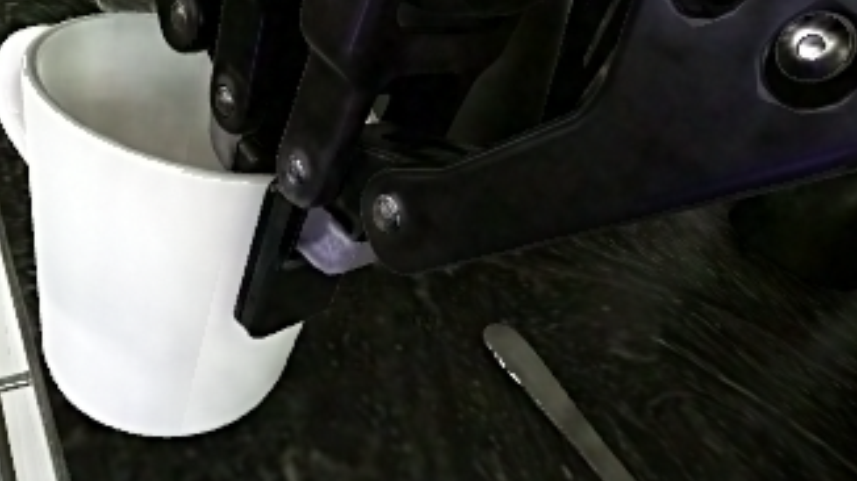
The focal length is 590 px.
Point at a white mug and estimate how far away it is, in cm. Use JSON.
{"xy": [145, 303], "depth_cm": 11.6}
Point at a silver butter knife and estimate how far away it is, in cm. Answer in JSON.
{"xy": [555, 398], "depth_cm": 22.1}
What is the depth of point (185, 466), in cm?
16.6
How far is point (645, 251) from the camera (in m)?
0.34
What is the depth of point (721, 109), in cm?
4.8
